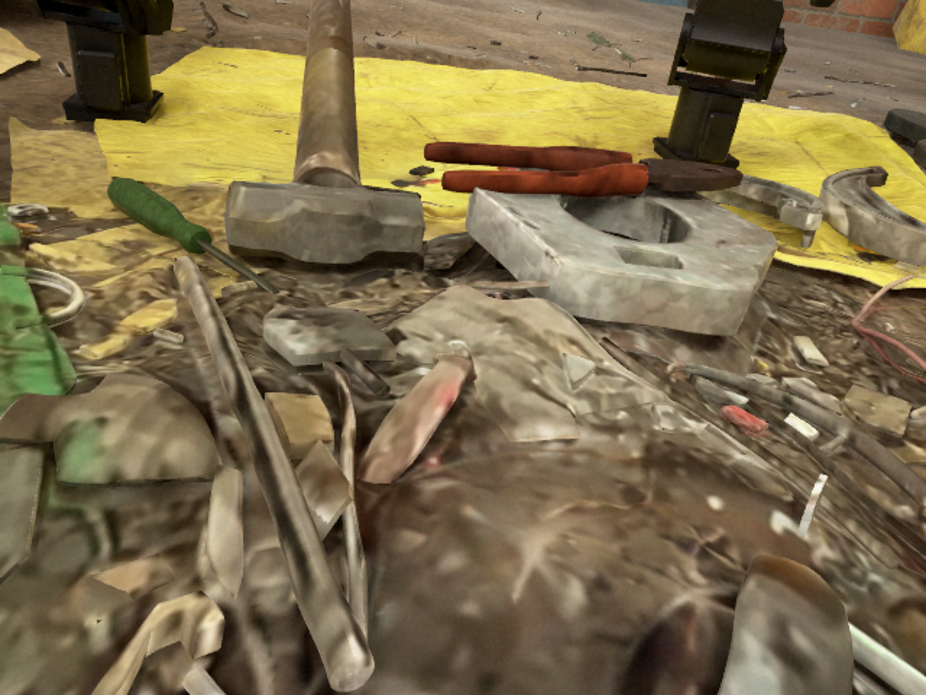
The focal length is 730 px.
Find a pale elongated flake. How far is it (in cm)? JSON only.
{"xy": [224, 511], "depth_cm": 21.7}
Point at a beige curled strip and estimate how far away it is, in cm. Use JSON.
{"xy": [200, 639], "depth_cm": 18.7}
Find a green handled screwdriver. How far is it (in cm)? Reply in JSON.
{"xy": [159, 223], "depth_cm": 39.9}
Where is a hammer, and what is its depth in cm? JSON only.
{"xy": [303, 232], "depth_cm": 39.3}
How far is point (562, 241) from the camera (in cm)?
35.3
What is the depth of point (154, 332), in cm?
31.3
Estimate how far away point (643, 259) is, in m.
0.364
